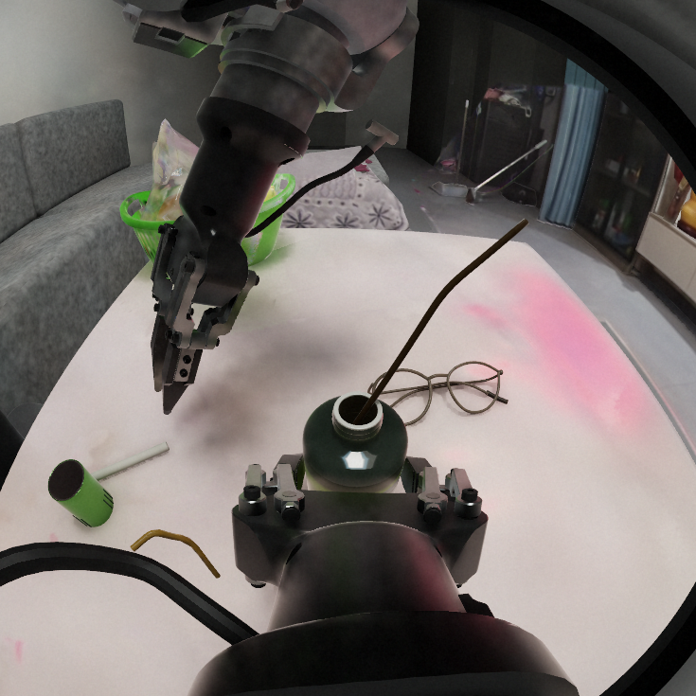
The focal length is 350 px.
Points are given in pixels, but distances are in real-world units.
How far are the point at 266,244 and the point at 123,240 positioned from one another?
89.4 cm

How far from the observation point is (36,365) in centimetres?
62.2

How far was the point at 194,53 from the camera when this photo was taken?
12.3 cm

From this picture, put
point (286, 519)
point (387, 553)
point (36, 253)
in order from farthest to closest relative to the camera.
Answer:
point (36, 253)
point (286, 519)
point (387, 553)

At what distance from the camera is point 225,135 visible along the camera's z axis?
147mm

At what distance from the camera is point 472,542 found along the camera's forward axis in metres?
0.10

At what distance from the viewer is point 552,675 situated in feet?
0.08

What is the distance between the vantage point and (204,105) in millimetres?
140

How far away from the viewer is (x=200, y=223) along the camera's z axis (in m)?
0.16

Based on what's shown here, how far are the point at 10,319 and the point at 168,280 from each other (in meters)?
0.74

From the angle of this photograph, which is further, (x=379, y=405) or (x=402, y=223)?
(x=402, y=223)

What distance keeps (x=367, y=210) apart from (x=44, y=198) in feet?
4.67

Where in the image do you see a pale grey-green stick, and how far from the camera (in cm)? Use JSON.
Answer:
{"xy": [137, 459], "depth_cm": 23.5}

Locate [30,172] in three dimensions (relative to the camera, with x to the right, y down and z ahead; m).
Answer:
(-1.355, -0.737, 0.889)

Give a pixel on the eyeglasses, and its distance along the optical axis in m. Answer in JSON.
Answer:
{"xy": [448, 385], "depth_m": 0.297}

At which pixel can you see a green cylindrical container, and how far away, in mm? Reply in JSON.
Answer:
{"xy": [93, 508], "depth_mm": 182}

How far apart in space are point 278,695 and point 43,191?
178.8cm

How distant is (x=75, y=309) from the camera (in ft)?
2.56

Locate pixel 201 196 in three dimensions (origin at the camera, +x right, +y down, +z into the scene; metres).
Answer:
(-0.077, -0.079, 0.158)

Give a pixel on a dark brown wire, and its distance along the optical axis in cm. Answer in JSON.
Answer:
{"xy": [381, 386], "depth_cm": 16.7}

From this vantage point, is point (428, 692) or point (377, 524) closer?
point (428, 692)
